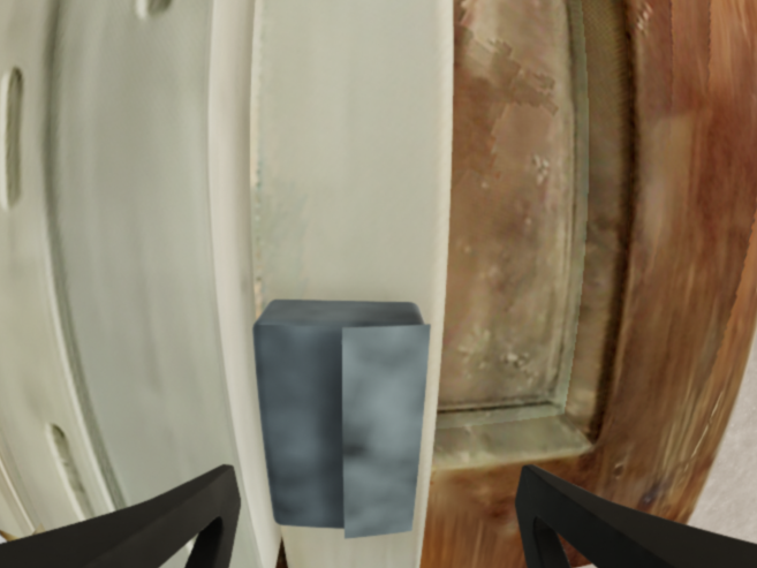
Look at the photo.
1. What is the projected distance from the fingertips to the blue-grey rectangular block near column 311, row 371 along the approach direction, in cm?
3 centimetres
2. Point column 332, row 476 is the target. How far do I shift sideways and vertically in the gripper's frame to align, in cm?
2 centimetres to the left, 2 centimetres down
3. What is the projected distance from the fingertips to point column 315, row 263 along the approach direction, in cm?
5 centimetres
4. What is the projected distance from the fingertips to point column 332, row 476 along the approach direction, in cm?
3 centimetres
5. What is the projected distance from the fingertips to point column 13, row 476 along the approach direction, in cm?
7 centimetres
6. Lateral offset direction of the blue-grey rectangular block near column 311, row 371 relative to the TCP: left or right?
left
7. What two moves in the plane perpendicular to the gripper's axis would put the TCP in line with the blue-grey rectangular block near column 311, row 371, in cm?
2 centimetres to the left, 2 centimetres up
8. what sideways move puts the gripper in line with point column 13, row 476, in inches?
9 inches to the left
